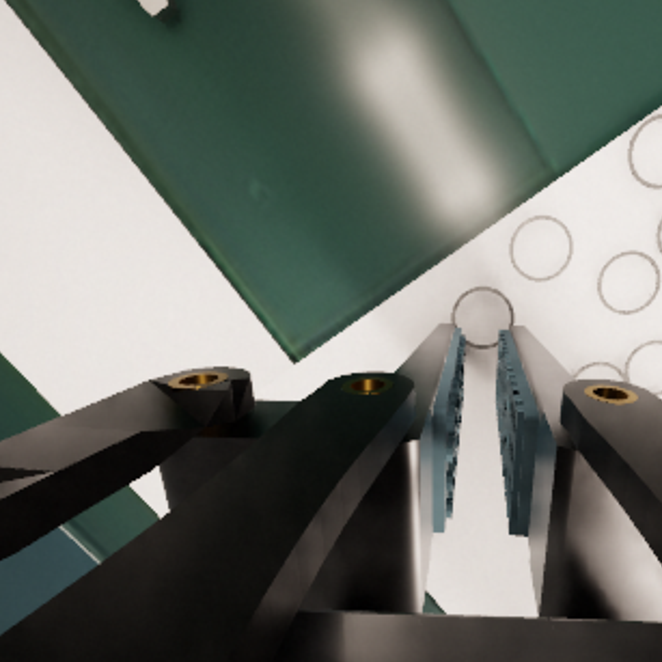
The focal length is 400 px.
Which sits further from the lens, pixel [1, 507] or pixel [305, 376]?
Answer: pixel [305, 376]
Does pixel [104, 210] appear closer to the camera than pixel [264, 561] in this picture? Answer yes or no.
Answer: no
Where along the depth axis is pixel [283, 479], counting from the camera?
Answer: 3.1cm
Find out if pixel [24, 369] is farther than 10cm from the camera
Answer yes or no.
Answer: yes
What distance separates pixel [283, 479] from pixel [104, 210]?
Answer: 13.6cm
Estimate the distance that separates pixel [406, 475] and pixel [24, 369].
Answer: 16.0cm
